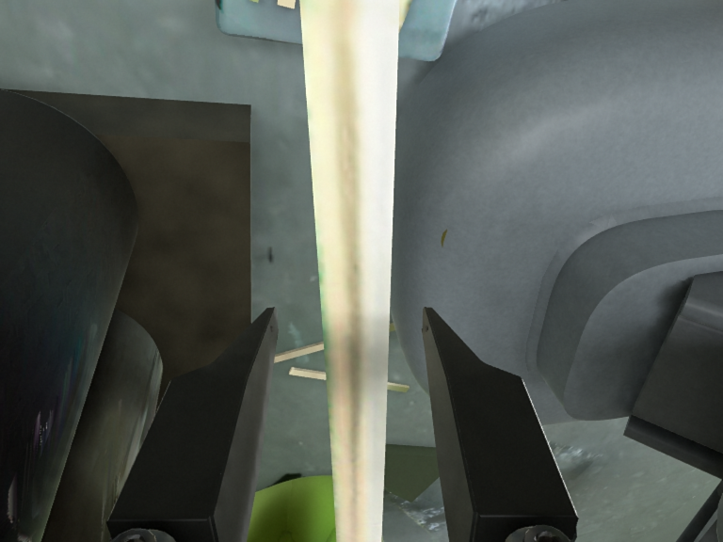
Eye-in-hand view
Input: Along the viewing direction, how far away is the pale wooden slat at pixel column 356, row 128?
(1) 0.051 meters
(2) 0.086 meters
Output: 2
Input: From the camera's viewpoint, is the surface at column 347, row 502 closer in than the surface at column 358, row 339?
(1) No
(2) Yes
Output: 1
Input: Camera-to-surface at column 381, row 6 range?
(1) 0.039 meters
(2) 0.020 meters
(3) 0.076 meters
(4) 0.011 meters
Output: 3
Input: Work out how far the surface at column 626, row 301 is from the camera's viewpoint.
(1) 0.483 meters
(2) 1.885 meters
(3) 0.954 meters
(4) 0.245 meters
Output: 1
Input: How far off is the pale wooden slat at pixel column 356, row 128 from the surface at column 681, row 400?
(1) 0.991 meters
(2) 0.316 meters
(3) 0.560 meters
(4) 1.755 meters
Output: 3
Input: What's the range from the camera to the surface at column 367, row 266?
(1) 0.189 meters
(2) 0.103 meters
(3) 0.057 meters
(4) 0.344 meters
Output: 2
